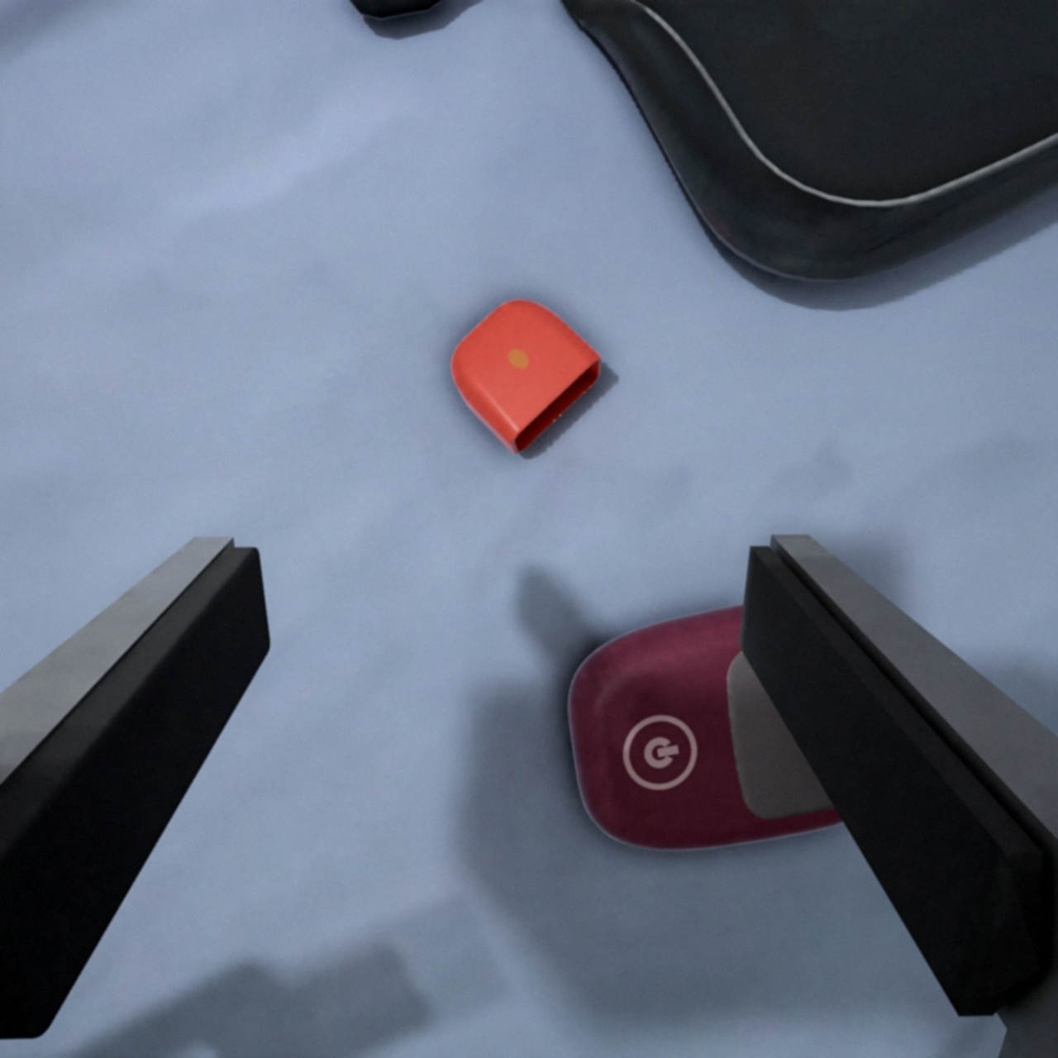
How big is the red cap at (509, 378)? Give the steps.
True size ≈ 2.8 cm
Endpoints: (474, 413), (566, 324)
Size in the image = sqrt((566 - 474)^2 + (413 - 324)^2) = 128 px
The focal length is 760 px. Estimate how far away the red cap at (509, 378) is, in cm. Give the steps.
Depth = focal length * true size / size in the image = 760 * 2.8 / 128 = 16.6 cm
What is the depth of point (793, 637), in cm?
6.9
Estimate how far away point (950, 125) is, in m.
0.175
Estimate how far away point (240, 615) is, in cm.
7.4
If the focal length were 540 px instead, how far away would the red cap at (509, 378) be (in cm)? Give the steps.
Depth = focal length * true size / size in the image = 540 * 2.8 / 128 = 11.8 cm
